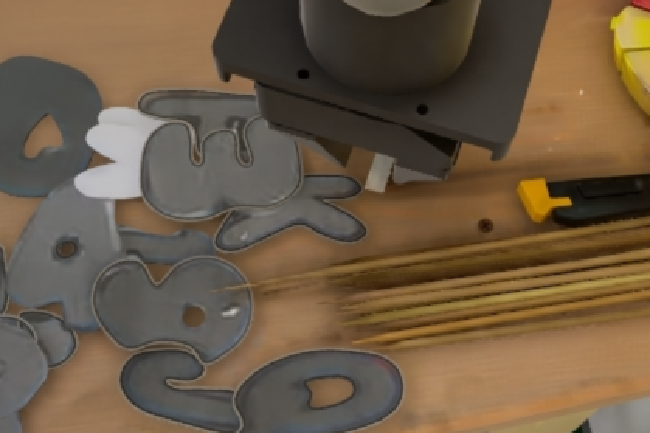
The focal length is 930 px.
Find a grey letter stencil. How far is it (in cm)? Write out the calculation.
Pixel: (267, 402)
Endpoints: (239, 416), (401, 370)
Span in the image = √((401 − 239)² + (416 − 370)²) = 168 px
Physical span ≈ 6.5 cm
Distance = focal length × physical span / span in the image = 930 × 6.5 / 168 = 36.0 cm
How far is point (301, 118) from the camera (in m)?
0.317
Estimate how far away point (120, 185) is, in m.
0.386
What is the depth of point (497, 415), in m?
0.370
